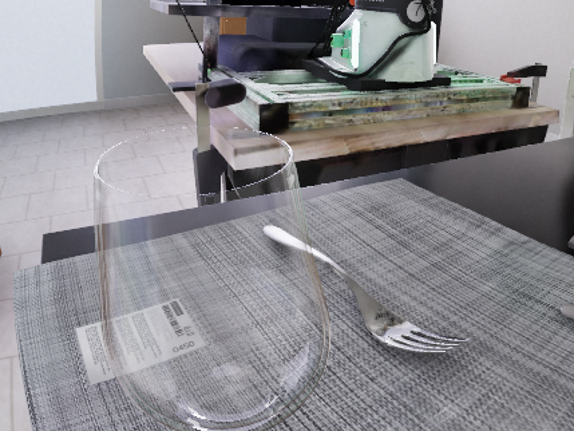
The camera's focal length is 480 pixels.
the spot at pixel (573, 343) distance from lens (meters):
0.214
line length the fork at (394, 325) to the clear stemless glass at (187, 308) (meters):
0.135
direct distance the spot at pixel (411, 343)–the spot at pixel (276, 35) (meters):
0.802
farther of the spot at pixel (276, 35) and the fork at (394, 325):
spot at pixel (276, 35)
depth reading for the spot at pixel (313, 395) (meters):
0.207
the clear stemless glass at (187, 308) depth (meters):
0.139
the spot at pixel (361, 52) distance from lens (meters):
0.682
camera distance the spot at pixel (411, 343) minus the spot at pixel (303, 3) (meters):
-0.843
